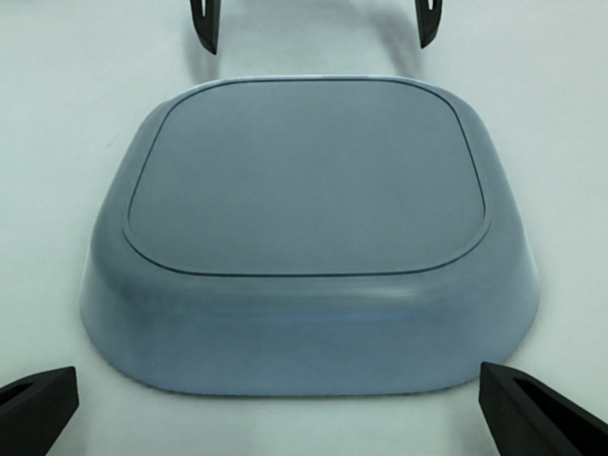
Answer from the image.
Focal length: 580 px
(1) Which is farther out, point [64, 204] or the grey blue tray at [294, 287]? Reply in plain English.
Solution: Point [64, 204], by depth.
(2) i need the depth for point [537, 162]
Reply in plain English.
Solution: Close to 209 millimeters.
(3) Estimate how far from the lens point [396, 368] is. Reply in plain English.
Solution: It's about 136 millimeters away.
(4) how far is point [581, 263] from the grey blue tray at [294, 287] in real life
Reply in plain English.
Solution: That's roughly 91 millimeters.
